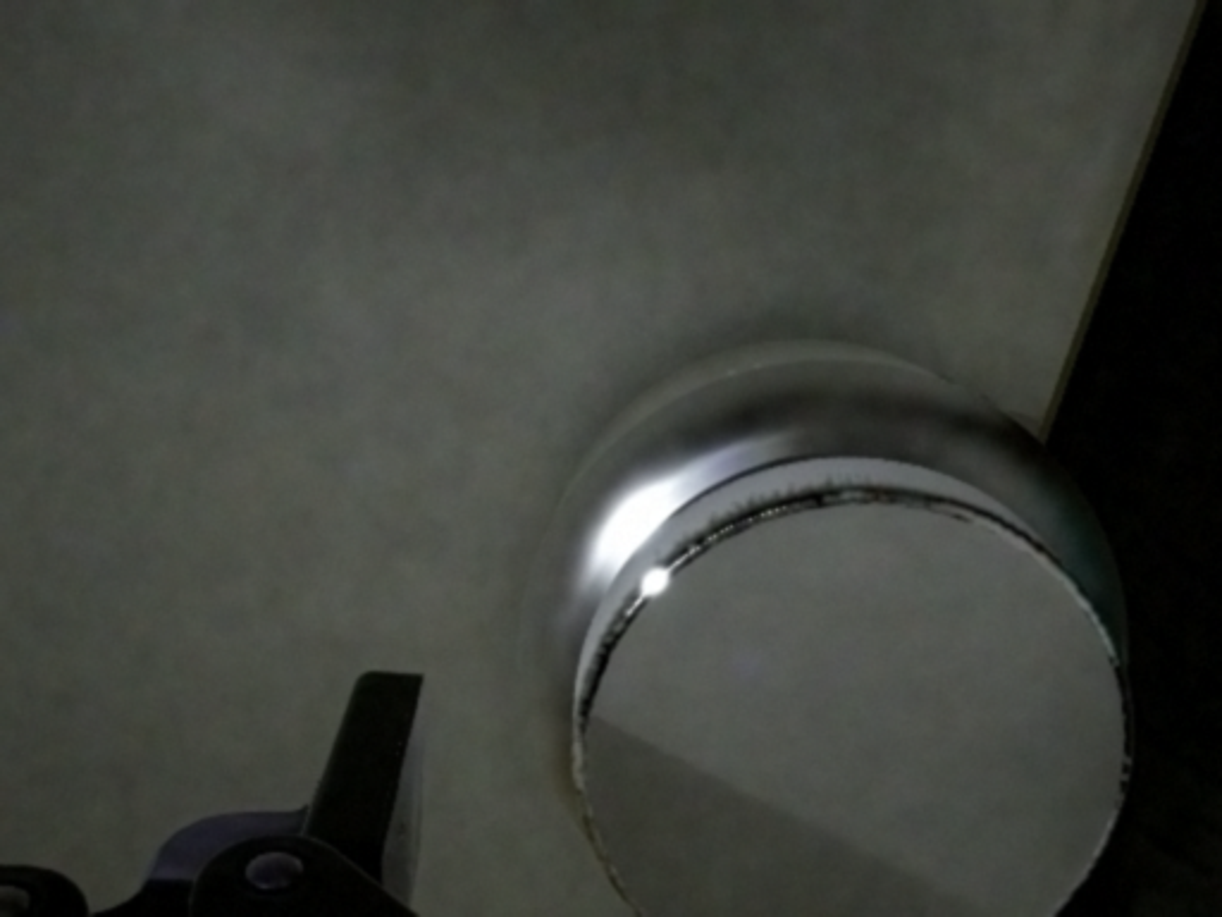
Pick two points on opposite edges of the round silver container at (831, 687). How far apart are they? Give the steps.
Actual span ≈ 6.1 cm
Opposite edges: (575, 687), (1130, 687)
Apparent span = 1130 - 575 = 555 px
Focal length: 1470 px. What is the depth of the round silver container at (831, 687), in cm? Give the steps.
Distance = focal length * actual span / apparent span = 1470 * 6.1 / 555 = 16.2 cm
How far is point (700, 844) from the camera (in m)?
0.167
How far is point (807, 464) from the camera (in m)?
0.168
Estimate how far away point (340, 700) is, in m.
0.232
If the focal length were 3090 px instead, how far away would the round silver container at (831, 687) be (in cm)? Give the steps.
Distance = focal length * actual span / apparent span = 3090 * 6.1 / 555 = 34.0 cm
